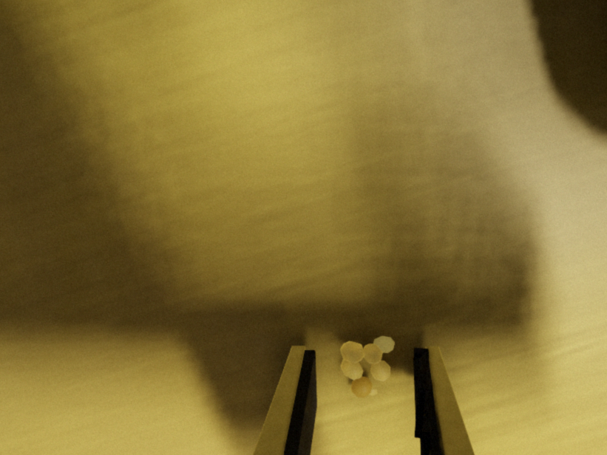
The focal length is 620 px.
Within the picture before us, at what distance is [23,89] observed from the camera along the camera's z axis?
17.2 cm

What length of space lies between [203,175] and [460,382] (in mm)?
101

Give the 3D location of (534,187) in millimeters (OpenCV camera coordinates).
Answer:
(64, -11, 167)

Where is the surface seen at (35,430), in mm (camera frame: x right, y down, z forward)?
(-88, 67, 213)

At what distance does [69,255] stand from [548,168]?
140 mm

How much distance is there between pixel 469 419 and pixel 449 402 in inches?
2.19

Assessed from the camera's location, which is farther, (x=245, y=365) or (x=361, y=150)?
(x=245, y=365)

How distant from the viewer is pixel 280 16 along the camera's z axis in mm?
158

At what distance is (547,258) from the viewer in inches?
6.83

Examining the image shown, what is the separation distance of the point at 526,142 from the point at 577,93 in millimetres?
18

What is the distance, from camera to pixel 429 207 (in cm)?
17.2

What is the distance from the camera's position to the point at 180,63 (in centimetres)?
16.5

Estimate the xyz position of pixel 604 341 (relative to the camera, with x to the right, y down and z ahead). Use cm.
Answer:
(9.3, 3.5, 18.1)

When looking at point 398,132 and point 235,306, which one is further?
point 235,306

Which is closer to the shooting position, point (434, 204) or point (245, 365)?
point (434, 204)

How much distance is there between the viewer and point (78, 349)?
0.200 meters

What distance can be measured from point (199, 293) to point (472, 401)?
0.302ft

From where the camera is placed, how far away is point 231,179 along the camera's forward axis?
0.575 ft

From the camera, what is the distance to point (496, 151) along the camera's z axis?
0.164m

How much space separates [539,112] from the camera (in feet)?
0.523

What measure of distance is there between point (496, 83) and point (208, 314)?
0.351ft
